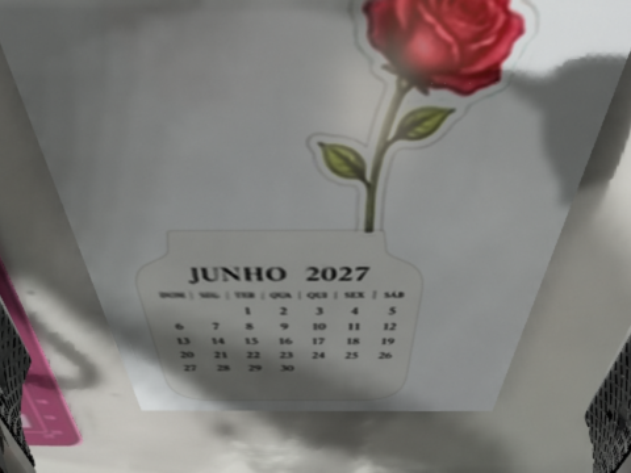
the depth at pixel (454, 404)?

0.207 m.

the depth at pixel (192, 271)?

0.161 m.

the depth at pixel (225, 226)?

0.150 m.

the depth at pixel (413, 296)?

0.168 m.

the depth at pixel (49, 167)?

0.137 m.

the depth at pixel (270, 337)?

0.181 m.

